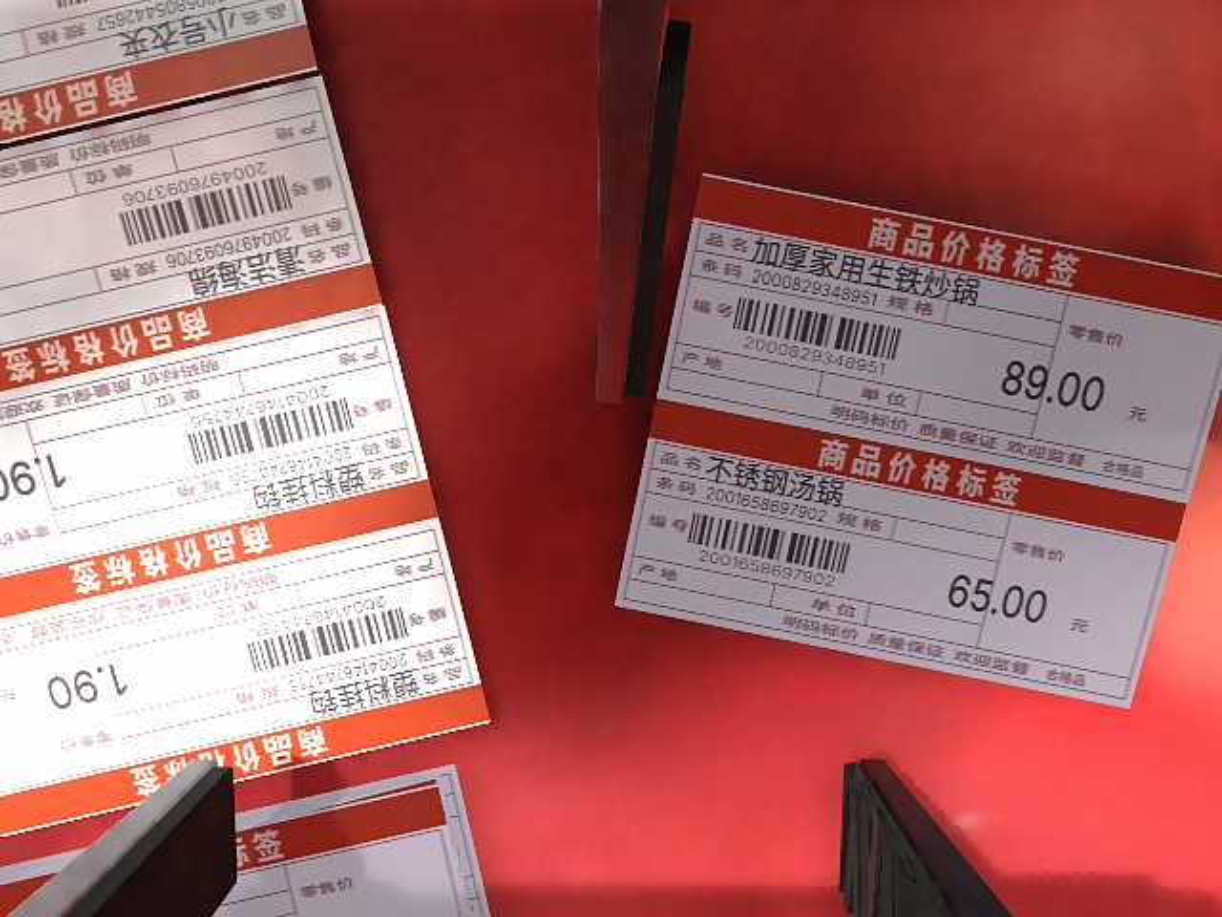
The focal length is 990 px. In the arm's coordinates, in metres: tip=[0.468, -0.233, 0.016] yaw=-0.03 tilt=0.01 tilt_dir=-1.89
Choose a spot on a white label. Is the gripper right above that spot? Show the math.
White label: at (833, 312)
Going straight down, the gripper lands at: (550, 749)
Gap right in the picture ≈ 0.050 m
Gap up in the picture ≈ 0.080 m
Picture right, in the arm's axes = (cos(yaw), sin(yaw)) = (cos(-0.03), sin(-0.03)) = (1.000, -0.030)
Picture up, in the arm's axes = (-sin(yaw), cos(yaw)) = (0.030, 1.000)
Move = gap right · picture right + gap up · picture up = 0.050 · (1.000, -0.030) + 0.080 · (0.030, 1.000) = (0.052, 0.079) m
New position = tip + move = (0.468, -0.233) + (0.052, 0.079) = (0.520, -0.154) m
Length of the move = √(0.052² + 0.079²) = 0.095 m
Lined up (within 0.02 m)? 0.095 ≥ 0.02, so no
